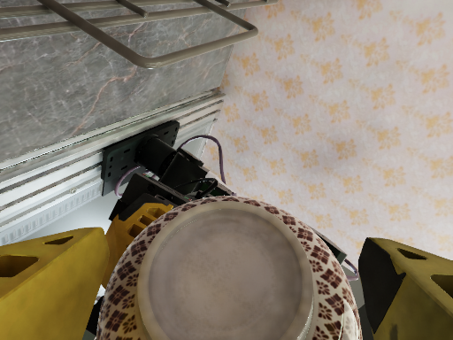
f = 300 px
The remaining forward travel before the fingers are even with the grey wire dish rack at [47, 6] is 11.0 cm.
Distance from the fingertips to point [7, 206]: 43.0 cm.
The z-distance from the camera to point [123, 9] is 37.7 cm.
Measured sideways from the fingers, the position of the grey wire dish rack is 10.5 cm to the left.
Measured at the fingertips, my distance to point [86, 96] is 38.4 cm.
